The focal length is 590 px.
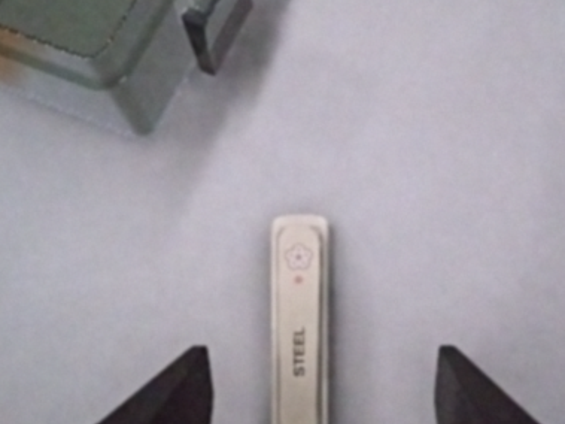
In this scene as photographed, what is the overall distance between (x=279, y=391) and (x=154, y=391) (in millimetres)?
51

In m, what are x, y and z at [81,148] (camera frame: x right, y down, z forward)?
(-0.055, -0.018, 0.170)

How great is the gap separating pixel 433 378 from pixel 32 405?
0.320 feet

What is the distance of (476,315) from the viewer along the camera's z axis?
0.480 feet

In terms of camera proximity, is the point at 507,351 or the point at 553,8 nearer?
the point at 507,351

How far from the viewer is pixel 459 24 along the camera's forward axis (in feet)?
0.574

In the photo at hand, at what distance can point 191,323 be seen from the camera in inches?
5.96

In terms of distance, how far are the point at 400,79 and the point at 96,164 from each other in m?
0.089

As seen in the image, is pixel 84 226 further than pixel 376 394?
Yes

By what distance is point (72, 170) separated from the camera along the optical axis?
0.168m

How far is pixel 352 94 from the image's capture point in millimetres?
170

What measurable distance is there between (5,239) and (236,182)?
0.204 ft

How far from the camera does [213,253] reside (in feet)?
0.515

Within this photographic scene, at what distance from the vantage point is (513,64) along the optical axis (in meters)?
0.169

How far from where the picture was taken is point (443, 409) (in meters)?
0.103

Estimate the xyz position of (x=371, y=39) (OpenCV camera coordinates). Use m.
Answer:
(0.027, -0.052, 0.175)

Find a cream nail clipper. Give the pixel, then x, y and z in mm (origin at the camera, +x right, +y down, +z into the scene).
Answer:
[300, 326], at (5, 27, 137)
